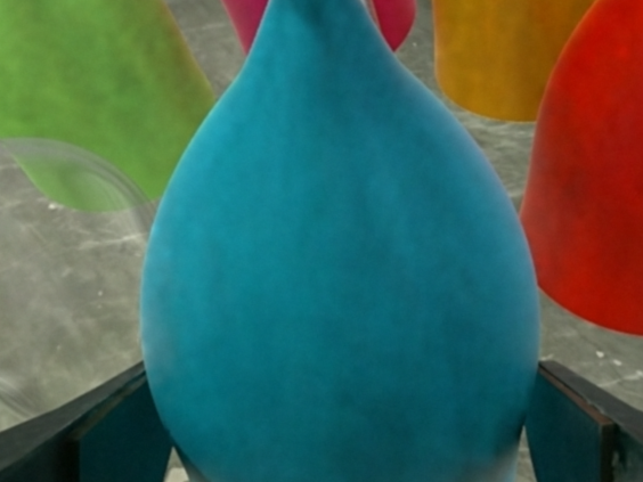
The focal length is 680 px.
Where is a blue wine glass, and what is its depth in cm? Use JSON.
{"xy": [324, 400], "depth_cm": 9.7}
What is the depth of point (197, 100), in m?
0.263
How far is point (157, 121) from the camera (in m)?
0.243
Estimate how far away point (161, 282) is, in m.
0.104
